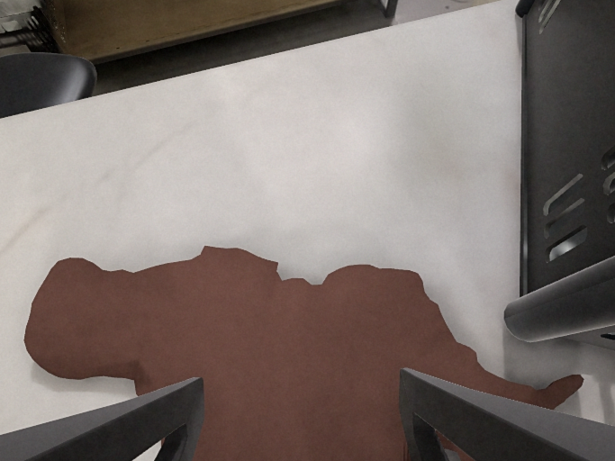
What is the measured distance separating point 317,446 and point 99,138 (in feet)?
0.74

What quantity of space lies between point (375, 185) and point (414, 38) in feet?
0.48

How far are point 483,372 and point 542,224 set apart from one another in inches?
3.38

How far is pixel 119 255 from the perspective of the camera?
0.19m

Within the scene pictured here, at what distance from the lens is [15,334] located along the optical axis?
175 mm

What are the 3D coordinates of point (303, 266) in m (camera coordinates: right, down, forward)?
(-0.002, 0.020, 0.189)

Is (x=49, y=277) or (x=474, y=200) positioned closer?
(x=49, y=277)

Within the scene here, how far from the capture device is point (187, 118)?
0.24 m

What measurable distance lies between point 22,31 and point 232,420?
168.3 cm

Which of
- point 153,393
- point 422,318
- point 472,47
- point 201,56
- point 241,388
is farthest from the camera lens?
point 201,56

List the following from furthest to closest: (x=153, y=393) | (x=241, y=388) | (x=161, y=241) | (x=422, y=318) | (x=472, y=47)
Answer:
1. (x=472, y=47)
2. (x=161, y=241)
3. (x=422, y=318)
4. (x=241, y=388)
5. (x=153, y=393)

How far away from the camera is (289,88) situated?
24.8 cm

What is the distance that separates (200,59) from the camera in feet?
5.15

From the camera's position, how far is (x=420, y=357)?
148mm

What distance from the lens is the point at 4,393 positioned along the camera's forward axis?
0.537ft

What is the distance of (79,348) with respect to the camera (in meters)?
0.15

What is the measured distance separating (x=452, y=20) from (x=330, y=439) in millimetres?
317

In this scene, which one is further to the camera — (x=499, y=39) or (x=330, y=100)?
(x=499, y=39)

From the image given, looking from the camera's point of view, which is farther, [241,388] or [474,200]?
[474,200]

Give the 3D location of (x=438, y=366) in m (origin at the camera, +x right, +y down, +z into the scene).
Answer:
(0.057, 0.059, 0.146)

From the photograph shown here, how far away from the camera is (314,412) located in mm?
134

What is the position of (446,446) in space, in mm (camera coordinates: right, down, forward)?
(60, 94, 146)

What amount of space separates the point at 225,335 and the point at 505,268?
15.4 cm
